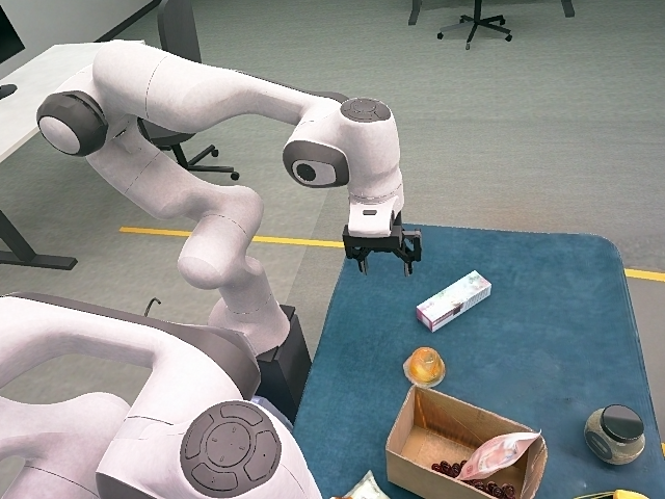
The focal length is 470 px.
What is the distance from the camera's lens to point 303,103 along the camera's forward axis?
2.542 feet

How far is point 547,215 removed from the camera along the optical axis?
2427mm

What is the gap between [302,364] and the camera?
1.312 meters

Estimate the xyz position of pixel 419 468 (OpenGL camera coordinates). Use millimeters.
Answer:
(143, -361, -771)

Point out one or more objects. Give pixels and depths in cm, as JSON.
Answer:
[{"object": "glass grain jar", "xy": [593, 439], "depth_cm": 86.5}, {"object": "orange jelly cup", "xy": [429, 364], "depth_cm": 100.8}, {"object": "pink snack bag", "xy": [503, 445], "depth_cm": 76.9}]

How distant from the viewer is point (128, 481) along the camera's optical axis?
0.360 meters

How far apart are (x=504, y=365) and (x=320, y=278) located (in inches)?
53.69

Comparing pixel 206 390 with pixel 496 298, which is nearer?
pixel 206 390

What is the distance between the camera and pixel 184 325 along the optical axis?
454 mm

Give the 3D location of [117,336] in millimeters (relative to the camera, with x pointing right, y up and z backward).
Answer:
(-202, -82, -441)

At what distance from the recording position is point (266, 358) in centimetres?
112.7

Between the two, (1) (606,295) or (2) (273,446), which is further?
(1) (606,295)

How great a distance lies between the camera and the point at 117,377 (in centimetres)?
206.2

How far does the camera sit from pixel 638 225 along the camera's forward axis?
2297 mm

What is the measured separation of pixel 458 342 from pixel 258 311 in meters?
0.474

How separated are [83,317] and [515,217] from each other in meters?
2.347

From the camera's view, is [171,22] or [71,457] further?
[171,22]

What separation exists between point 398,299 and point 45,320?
900 millimetres
